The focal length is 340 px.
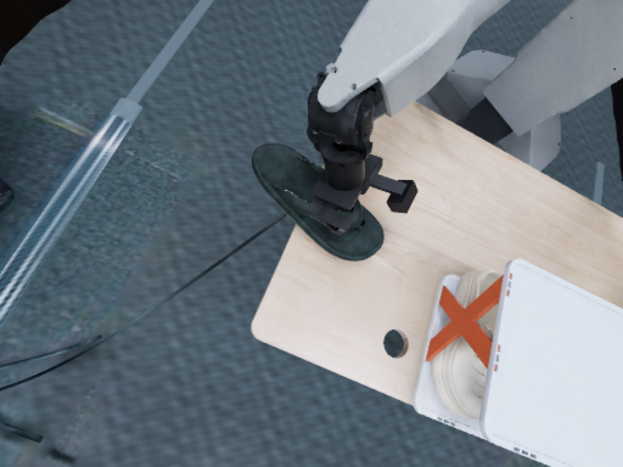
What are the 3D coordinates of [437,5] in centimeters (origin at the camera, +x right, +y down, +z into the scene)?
(12.3, -22.3, 33.6)

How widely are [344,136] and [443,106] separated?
1.027m

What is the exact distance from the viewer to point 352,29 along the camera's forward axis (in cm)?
36.2

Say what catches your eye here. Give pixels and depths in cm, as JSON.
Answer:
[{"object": "white shoe rack", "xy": [535, 389], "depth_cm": 46.6}]

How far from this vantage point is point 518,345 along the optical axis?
477 mm

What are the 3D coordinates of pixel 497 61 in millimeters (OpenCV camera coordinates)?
(632, -586, 1168)

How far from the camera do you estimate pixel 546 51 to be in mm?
767

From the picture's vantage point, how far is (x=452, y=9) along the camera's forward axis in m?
0.332

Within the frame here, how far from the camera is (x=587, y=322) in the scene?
0.520 metres

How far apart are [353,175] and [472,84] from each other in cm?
91.6

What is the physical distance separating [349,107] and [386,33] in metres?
0.079

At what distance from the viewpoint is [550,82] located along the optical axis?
2.607ft

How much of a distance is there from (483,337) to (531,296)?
9.5cm

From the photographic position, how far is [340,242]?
61.1 centimetres

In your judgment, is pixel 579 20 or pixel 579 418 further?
pixel 579 20

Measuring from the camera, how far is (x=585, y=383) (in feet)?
1.608

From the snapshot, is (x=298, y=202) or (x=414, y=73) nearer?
(x=414, y=73)
